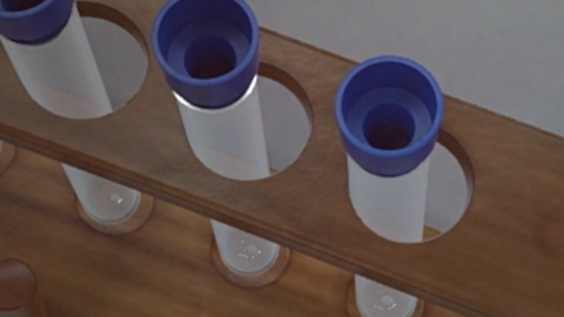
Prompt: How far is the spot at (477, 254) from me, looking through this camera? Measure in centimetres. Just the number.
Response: 31.9

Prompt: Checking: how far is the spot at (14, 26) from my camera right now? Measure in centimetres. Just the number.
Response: 29.2

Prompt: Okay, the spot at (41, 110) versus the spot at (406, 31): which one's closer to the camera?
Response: spot at (41, 110)

